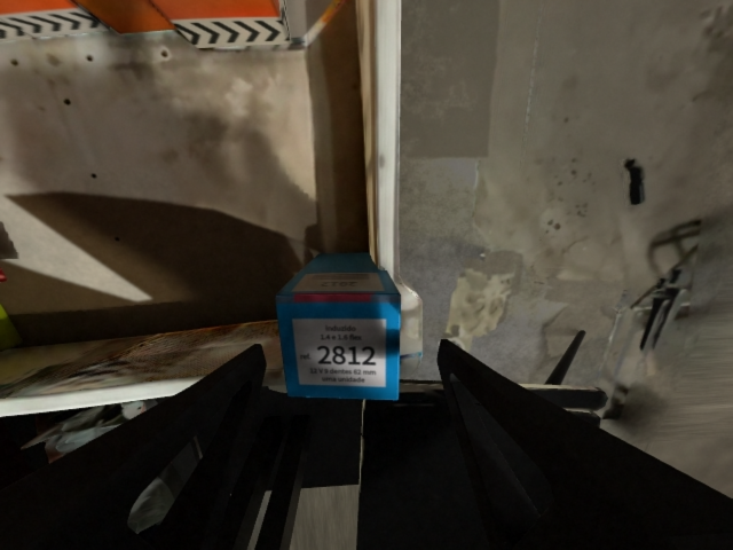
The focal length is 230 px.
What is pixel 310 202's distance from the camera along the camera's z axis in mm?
223

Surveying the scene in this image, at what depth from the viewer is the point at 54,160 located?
201 mm

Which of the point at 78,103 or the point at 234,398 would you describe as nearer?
the point at 234,398

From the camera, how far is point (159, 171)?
20.9cm

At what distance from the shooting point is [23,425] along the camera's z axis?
0.709 meters

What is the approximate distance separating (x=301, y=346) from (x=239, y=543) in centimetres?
67.6

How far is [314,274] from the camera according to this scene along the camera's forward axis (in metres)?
0.151

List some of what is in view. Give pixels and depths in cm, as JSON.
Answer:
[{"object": "blue box", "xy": [325, 328], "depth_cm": 11.7}]

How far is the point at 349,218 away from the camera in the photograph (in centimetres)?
22.9

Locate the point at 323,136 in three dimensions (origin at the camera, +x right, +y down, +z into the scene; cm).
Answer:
(-4.0, -12.7, 21.0)

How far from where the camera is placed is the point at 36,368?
0.204 meters

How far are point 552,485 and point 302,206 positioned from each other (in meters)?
0.231

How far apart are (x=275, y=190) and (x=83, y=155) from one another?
0.166 m

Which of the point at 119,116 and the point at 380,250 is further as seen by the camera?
the point at 119,116

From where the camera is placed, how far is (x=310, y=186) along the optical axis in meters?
0.219

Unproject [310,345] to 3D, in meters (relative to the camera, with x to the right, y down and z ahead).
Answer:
(-0.029, 0.037, 0.120)

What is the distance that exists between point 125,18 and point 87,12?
0.023 meters

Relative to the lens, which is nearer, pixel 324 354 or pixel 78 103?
pixel 324 354
